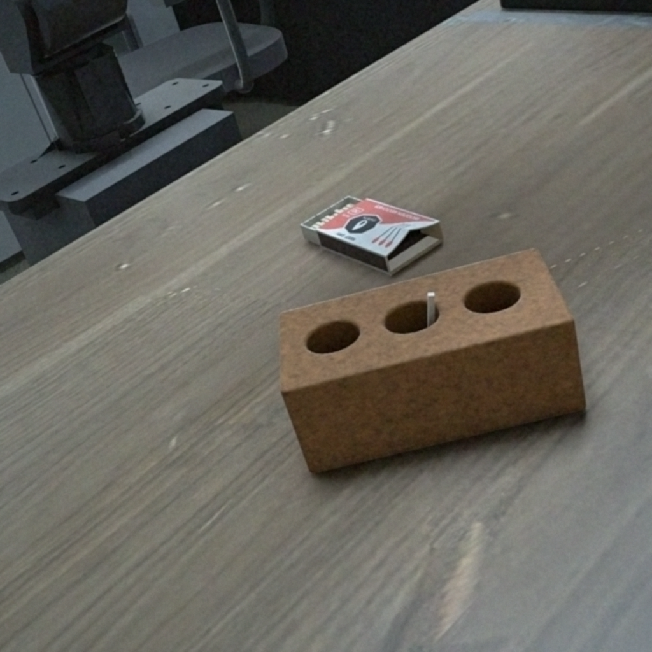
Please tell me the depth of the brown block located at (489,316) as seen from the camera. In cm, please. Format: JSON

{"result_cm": 32.1}

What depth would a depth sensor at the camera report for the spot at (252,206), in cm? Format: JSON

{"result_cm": 54.5}

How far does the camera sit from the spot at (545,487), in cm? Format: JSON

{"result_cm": 30.3}

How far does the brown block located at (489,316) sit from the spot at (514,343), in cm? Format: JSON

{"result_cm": 1.5}

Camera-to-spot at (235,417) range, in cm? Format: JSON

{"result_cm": 37.9}

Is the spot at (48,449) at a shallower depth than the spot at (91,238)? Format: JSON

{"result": true}

